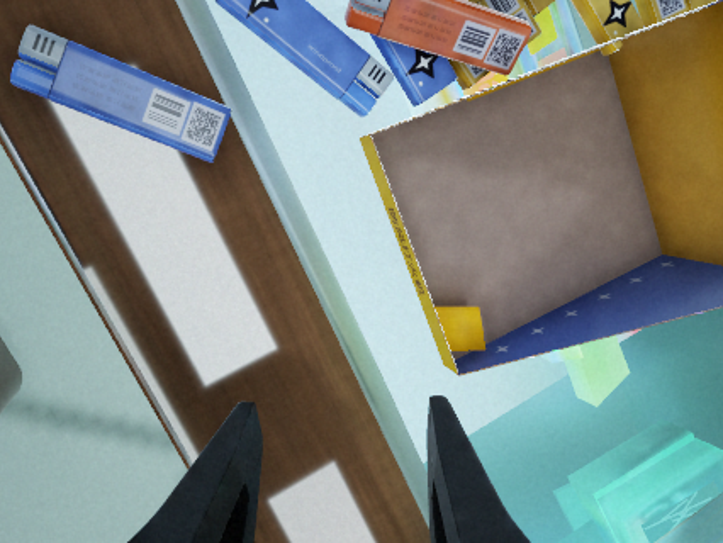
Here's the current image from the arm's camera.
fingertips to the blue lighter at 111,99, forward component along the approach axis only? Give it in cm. 16.1 cm
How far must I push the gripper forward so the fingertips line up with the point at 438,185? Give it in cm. 19.1 cm
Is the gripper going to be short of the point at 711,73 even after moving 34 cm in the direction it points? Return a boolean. false
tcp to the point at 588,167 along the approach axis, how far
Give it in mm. 220 mm
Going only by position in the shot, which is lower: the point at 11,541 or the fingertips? the point at 11,541
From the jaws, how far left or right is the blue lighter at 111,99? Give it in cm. 10.2 cm to the left
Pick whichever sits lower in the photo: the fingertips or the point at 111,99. the fingertips
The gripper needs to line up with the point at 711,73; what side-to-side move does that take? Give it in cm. 15.7 cm to the right
